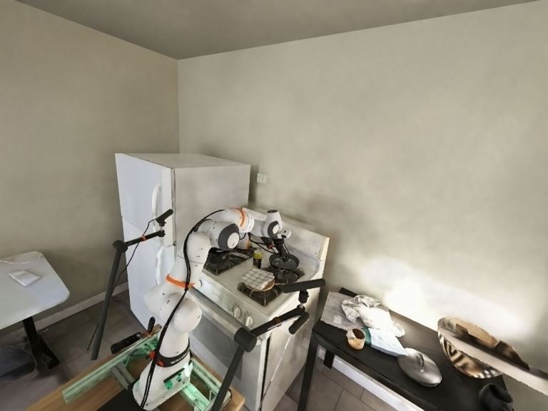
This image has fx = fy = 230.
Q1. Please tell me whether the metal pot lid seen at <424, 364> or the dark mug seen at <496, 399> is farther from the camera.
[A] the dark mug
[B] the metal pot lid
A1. [B]

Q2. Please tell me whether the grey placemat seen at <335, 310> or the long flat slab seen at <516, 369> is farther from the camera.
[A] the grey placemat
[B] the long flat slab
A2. [A]

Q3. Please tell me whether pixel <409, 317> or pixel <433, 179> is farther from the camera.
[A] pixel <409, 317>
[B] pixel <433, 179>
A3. [A]

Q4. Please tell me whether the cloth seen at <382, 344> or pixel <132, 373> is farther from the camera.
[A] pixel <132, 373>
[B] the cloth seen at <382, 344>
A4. [B]

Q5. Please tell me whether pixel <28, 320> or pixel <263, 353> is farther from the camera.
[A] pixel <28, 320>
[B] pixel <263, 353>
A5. [A]

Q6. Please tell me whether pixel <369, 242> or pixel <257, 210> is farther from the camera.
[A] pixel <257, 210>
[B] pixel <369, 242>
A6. [A]

